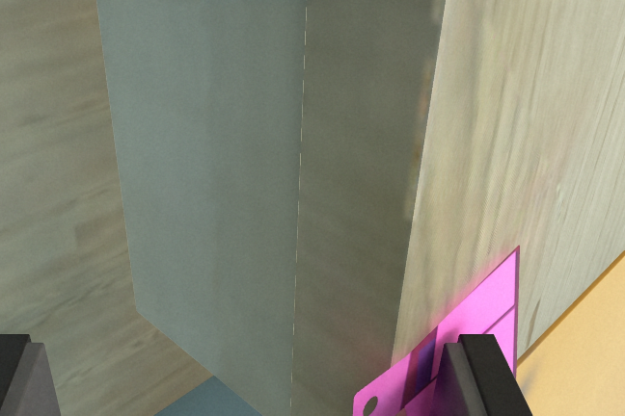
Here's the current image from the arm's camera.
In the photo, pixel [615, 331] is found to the right of the gripper.
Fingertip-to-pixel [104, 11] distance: 11.1 cm.
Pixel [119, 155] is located 10.2 cm from the end effector's fingertips.
